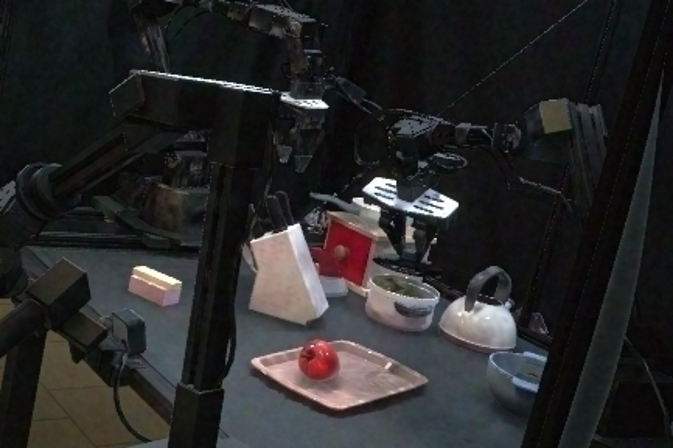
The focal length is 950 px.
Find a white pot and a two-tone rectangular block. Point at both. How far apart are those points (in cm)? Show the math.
White pot: pixel (392, 304), depth ≈ 147.4 cm
Two-tone rectangular block: pixel (142, 280), depth ≈ 137.3 cm
Difference in the image plane ≈ 37.8 cm
Depth difference = 147.4 − 137.3 = 10.1 cm
Total distance = √(difference in the image plane² + depth difference²) = √(37.8² + 10.1²) = 39.1 cm
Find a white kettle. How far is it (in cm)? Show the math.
Pixel: (465, 321)
Opposite edges: (477, 273), (477, 351)
Apparent size = 351 − 273 = 78 px
True size ≈ 11.9 cm
Distance from the camera = focal length × true size / apparent size = 950 × 11.9 / 78 = 144.9 cm
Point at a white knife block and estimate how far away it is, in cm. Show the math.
Pixel: (291, 282)
Opposite edges: (252, 291), (315, 269)
Apparent size = √((315 − 252)² + (291 − 269)²) = 67 px
True size ≈ 10.5 cm
Distance from the camera = focal length × true size / apparent size = 950 × 10.5 / 67 = 148.9 cm
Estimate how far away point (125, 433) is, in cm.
261.1
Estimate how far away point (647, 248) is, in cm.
144.0
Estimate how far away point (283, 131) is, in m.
1.95
